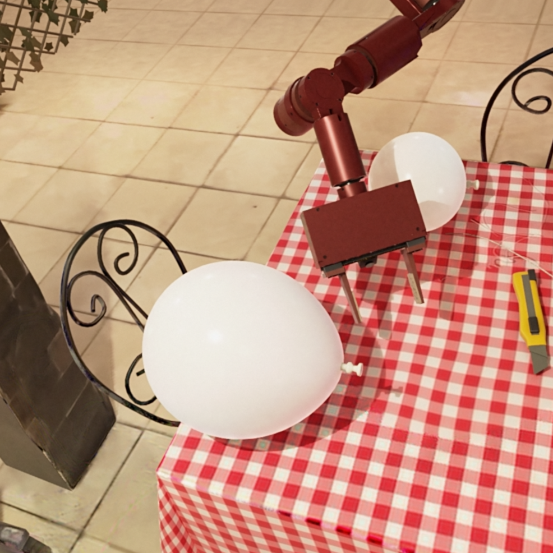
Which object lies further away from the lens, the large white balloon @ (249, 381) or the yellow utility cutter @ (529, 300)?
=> The yellow utility cutter.
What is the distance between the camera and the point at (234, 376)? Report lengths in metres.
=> Approximately 0.784 m.
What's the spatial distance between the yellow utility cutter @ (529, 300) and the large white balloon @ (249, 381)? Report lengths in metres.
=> Approximately 0.421 m.
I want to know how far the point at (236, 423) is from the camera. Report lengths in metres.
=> Approximately 0.812 m.
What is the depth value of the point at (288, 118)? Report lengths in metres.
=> Approximately 0.974 m.
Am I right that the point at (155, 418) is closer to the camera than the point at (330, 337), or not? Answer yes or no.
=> No.
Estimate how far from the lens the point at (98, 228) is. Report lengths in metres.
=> Approximately 1.228 m.
